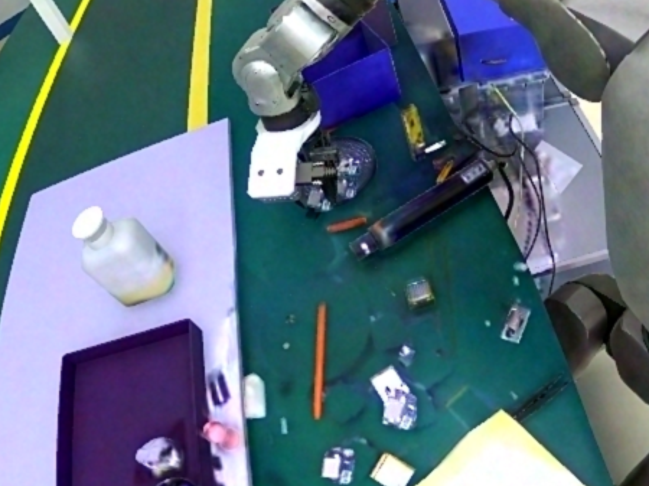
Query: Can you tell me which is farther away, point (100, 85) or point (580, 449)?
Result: Point (100, 85)
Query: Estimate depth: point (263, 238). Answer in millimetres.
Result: 663 mm
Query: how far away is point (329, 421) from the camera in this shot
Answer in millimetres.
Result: 504 mm
